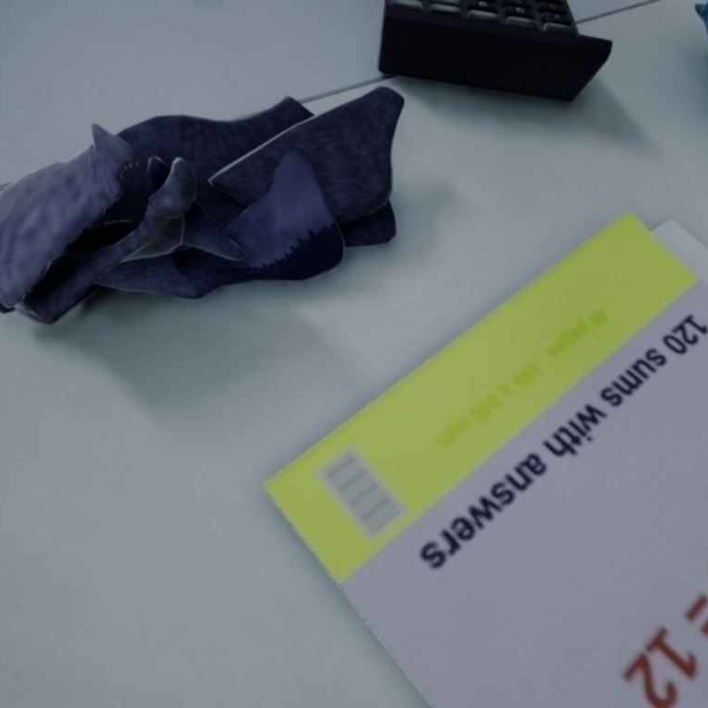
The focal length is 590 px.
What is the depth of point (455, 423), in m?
0.205
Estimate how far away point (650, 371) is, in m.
0.222
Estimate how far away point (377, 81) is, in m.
0.340
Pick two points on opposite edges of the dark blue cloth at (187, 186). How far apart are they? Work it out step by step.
Real size ≈ 7.4 cm
Opposite edges: (175, 115), (206, 294)
Apparent size = √((206 - 175)² + (294 - 115)²) = 182 px
